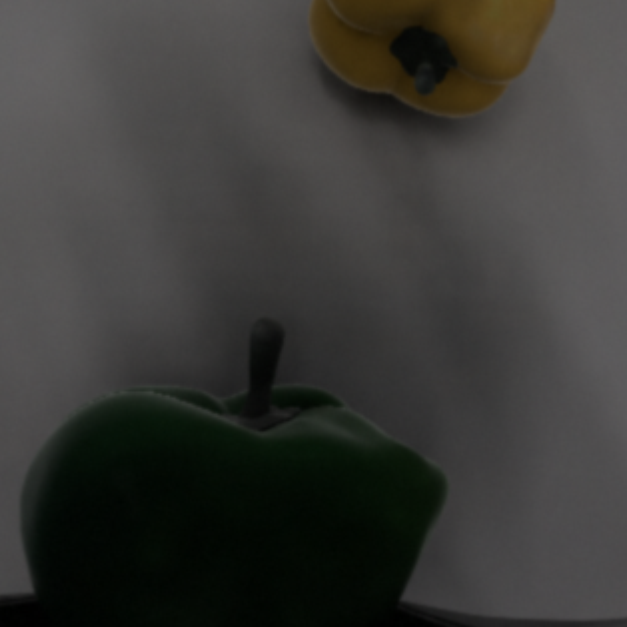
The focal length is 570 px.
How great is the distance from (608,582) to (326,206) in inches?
6.54

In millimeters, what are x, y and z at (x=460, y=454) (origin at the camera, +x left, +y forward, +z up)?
(-46, 170, -44)

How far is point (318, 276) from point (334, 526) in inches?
3.87

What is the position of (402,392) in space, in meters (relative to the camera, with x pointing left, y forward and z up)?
(-0.027, 0.170, -0.024)

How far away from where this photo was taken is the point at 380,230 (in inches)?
6.89

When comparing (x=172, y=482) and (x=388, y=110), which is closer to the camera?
(x=172, y=482)

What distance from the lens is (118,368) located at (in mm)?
162

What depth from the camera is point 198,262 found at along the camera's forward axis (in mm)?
168

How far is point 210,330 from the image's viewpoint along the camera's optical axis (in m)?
0.166

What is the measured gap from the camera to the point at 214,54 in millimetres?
176

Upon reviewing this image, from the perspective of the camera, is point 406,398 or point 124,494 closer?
point 124,494

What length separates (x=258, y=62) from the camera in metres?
0.177

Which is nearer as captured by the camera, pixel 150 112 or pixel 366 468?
pixel 366 468

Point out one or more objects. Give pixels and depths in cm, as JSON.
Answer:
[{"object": "green bell pepper", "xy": [288, 518], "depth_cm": 8.1}]

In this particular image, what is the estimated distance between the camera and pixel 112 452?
0.247 feet

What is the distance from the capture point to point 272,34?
0.179 meters

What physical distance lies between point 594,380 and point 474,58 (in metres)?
0.114
